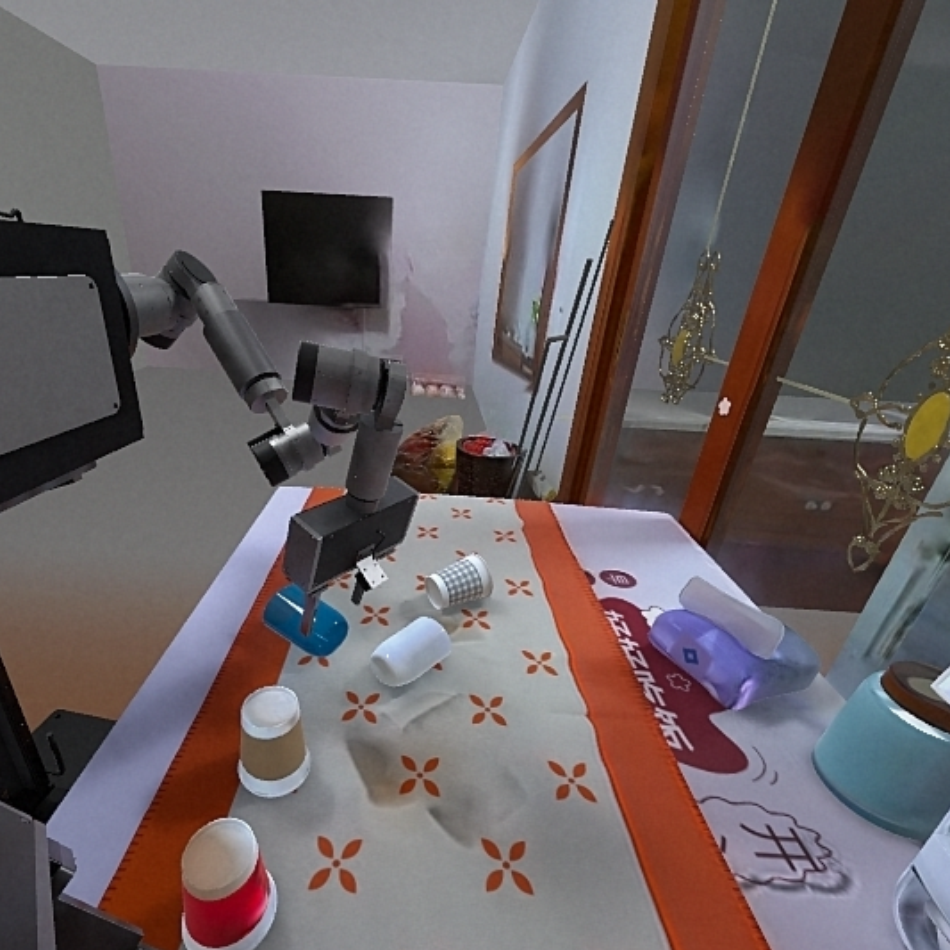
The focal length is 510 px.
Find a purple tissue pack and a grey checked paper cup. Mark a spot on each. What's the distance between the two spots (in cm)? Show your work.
Purple tissue pack: at (778, 662), depth ≈ 63.1 cm
Grey checked paper cup: at (451, 585), depth ≈ 76.2 cm
Offset in the image plane ≈ 40.2 cm
Depth offset = 76.2 - 63.1 = 13.1 cm
Distance = √(offset in the image plane² + depth offset²) = √(40.2² + 13.1²) = 42.3 cm
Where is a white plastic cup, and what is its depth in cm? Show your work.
Location: (393, 667)
Edges: (376, 676), (445, 629)
Size in the image = √((445 - 376)² + (676 - 629)²) = 83 px
True size ≈ 10.6 cm
Depth = focal length · true size / size in the image = 510 · 10.6 / 83 = 65.1 cm
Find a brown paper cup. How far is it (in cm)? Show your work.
Location: (271, 719)
Edges: (240, 741), (304, 741)
Size in the image = 304 - 240 = 64 px
True size ≈ 6.1 cm
Depth = focal length · true size / size in the image = 510 · 6.1 / 64 = 48.6 cm
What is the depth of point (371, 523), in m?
0.55
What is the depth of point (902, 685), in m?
0.49
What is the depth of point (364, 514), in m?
0.54
